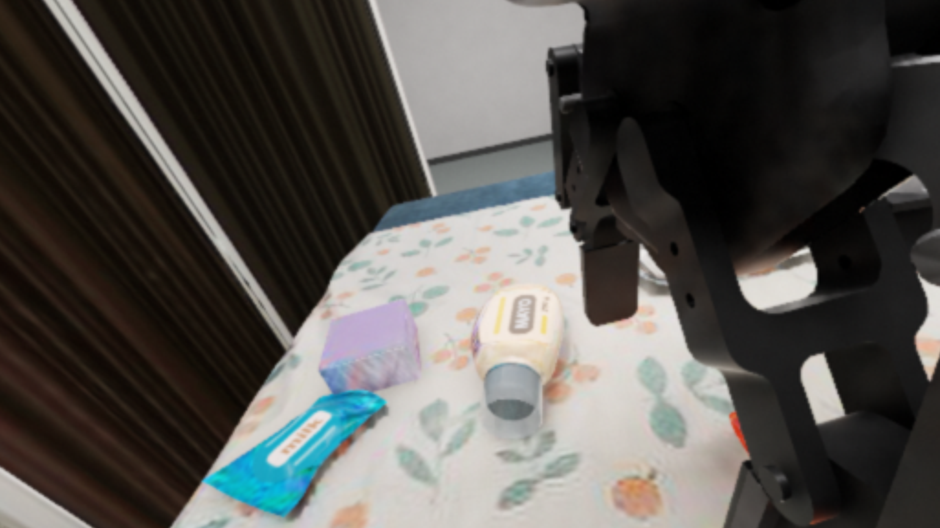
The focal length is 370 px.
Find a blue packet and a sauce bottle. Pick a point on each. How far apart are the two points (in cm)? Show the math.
Blue packet: pixel (292, 462), depth ≈ 25.4 cm
Sauce bottle: pixel (508, 318), depth ≈ 31.5 cm
Difference in the image plane ≈ 17.1 cm
Depth difference = 31.5 − 25.4 = 6.1 cm
Straight-line distance = √(difference in the image plane² + depth difference²) = √(17.1² + 6.1²) = 18.2 cm
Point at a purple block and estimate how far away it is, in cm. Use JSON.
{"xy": [374, 362], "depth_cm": 30.9}
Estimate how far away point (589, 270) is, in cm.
14.5
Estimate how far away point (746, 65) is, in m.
0.047
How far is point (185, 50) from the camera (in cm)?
64.4
